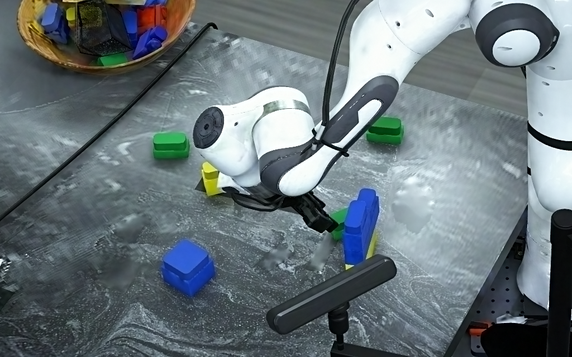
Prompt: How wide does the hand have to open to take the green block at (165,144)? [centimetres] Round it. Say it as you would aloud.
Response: five centimetres

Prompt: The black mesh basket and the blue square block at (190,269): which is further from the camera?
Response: the black mesh basket

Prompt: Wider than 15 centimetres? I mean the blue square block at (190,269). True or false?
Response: false

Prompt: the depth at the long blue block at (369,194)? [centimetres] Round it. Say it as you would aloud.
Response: two hundred sixty-nine centimetres

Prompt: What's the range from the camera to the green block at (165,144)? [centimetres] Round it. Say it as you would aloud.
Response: two hundred ninety centimetres

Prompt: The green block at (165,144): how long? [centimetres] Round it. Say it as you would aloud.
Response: seven centimetres

